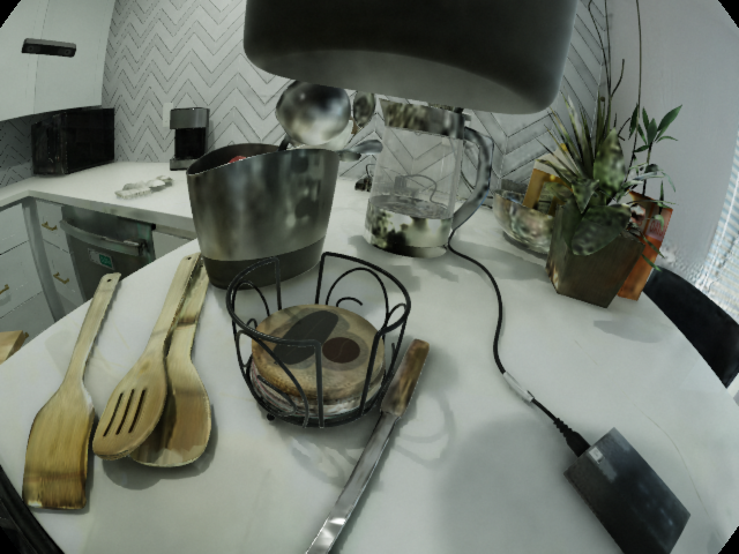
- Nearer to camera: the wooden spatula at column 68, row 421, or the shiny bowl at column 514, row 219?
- the wooden spatula
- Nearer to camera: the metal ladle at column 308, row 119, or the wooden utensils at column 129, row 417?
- the wooden utensils
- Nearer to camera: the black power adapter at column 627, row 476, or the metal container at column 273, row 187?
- the black power adapter
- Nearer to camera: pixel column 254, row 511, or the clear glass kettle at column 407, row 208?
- pixel column 254, row 511
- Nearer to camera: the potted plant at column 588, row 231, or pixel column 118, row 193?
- the potted plant at column 588, row 231
